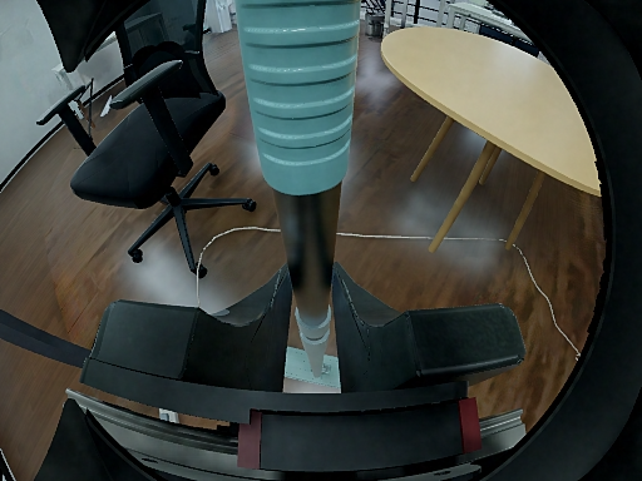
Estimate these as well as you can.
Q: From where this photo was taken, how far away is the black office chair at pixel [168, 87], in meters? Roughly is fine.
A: 0.90
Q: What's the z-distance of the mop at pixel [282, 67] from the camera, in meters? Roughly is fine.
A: 0.04
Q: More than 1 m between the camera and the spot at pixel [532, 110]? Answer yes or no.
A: no
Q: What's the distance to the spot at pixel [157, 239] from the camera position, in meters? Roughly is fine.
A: 1.24
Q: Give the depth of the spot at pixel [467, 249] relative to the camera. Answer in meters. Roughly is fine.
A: 1.15
